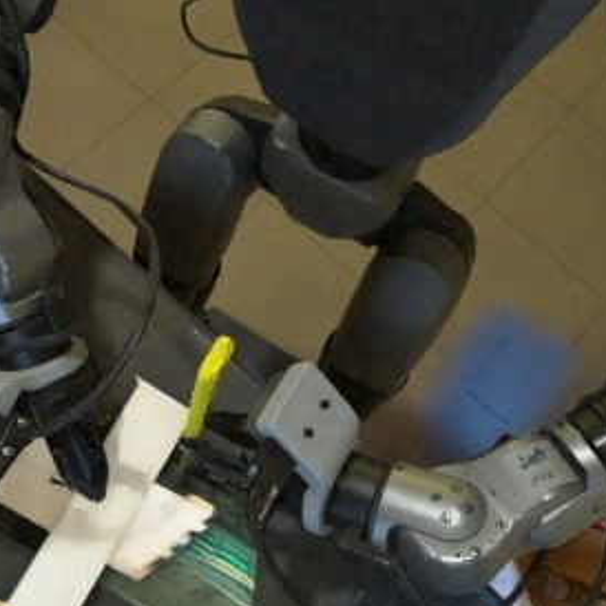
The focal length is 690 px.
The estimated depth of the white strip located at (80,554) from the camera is 46.3cm.
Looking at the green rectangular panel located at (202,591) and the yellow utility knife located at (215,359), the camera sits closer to the yellow utility knife.
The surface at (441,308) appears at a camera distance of 65.7cm.
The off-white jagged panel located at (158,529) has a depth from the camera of 48.1cm.
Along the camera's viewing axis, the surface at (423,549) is 36.4cm out.
